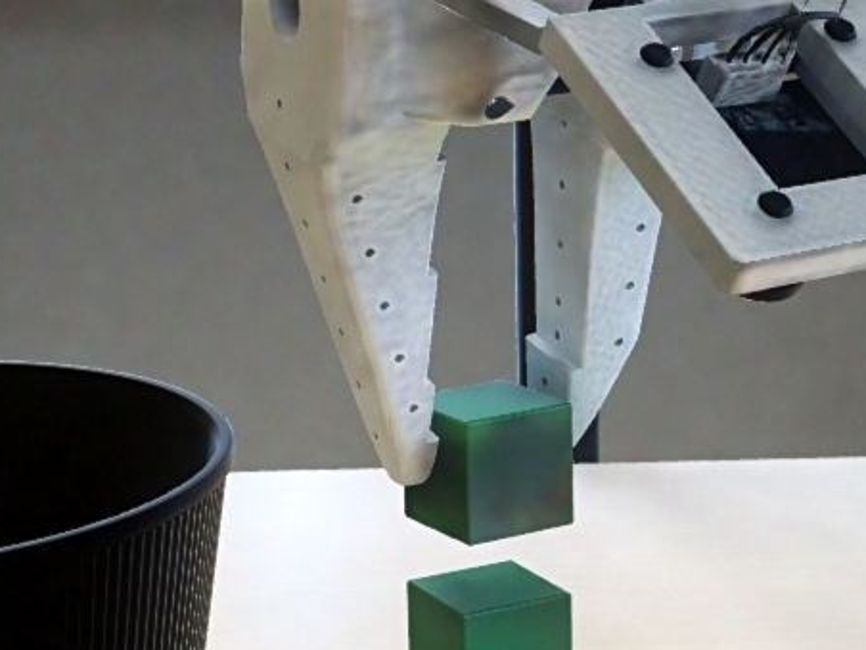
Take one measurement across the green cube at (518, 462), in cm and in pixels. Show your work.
Physical size ≈ 2.2 cm
Edges: (433, 464), (572, 461)
Size in the image = √((572 − 433)² + (464 − 461)²) = 139 px
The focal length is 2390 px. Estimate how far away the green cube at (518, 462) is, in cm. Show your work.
Depth = focal length × physical size ÷ size in the image = 2390 × 2.2 ÷ 139 = 37.8 cm
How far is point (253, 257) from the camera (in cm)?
128.7
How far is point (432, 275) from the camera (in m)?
0.357
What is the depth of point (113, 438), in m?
0.448
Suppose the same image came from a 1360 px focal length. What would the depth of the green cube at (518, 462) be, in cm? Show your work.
Depth = focal length × physical size ÷ size in the image = 1360 × 2.2 ÷ 139 = 21.5 cm
